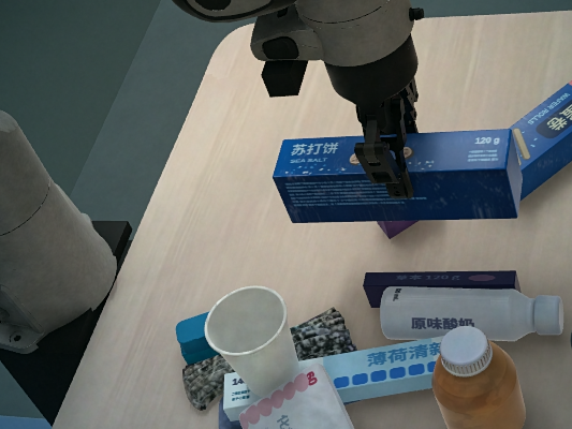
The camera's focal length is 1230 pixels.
In this image, the spot at pixel column 490, row 272 is behind the spot at pixel column 375, row 67 by roughly 16.6 centimeters.
The camera is separated from the white cup located at column 269, row 348 by 106.9 centimeters.
Between the spot at pixel column 84, row 327 and the spot at pixel column 229, row 299, the one lying at greater depth is the spot at pixel column 84, row 327.
